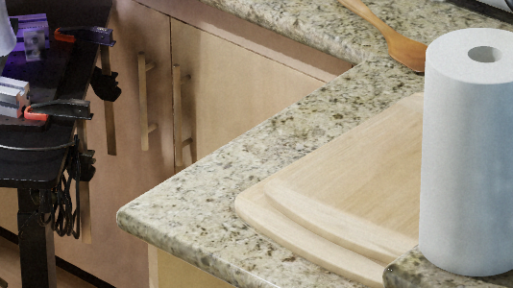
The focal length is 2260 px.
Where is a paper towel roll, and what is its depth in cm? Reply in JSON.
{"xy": [484, 73], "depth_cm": 266.8}
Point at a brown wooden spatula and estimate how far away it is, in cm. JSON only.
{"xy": [413, 60], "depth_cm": 347.3}
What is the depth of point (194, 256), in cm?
307.6
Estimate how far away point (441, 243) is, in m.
2.798
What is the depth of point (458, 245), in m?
2.784
